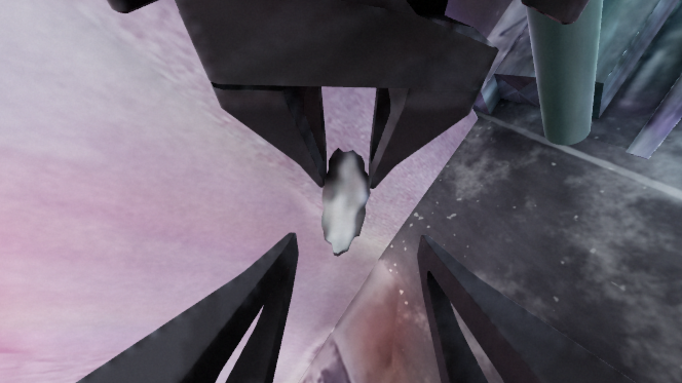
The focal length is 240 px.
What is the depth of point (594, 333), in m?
0.21
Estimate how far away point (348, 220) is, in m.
0.12
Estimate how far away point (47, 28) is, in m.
0.13
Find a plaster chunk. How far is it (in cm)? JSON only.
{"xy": [350, 191], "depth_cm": 12.6}
